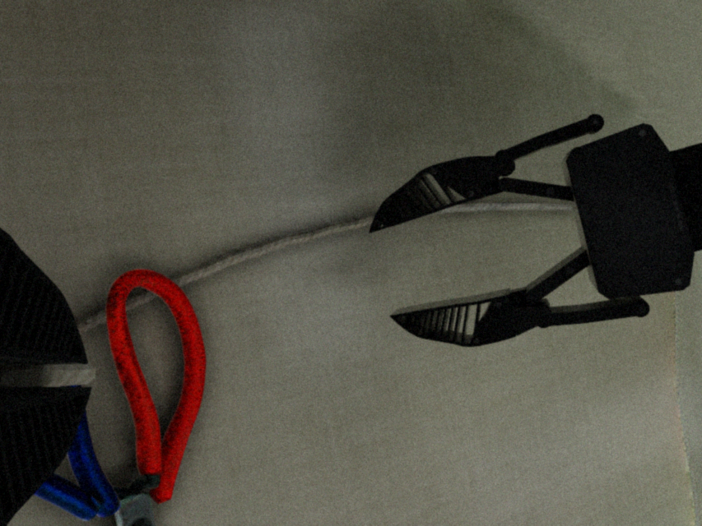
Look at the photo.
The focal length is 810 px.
Is pixel (631, 301) at less than 0.2 meters from the camera? True or false? Answer: False.
Pixel (232, 262) is how far from the camera? Answer: About 0.445 meters.
how far is it pixel (631, 301) to pixel (142, 477) Answer: About 0.257 meters.
Give the depth of pixel (644, 166) relative to the camera. Answer: About 0.383 meters.
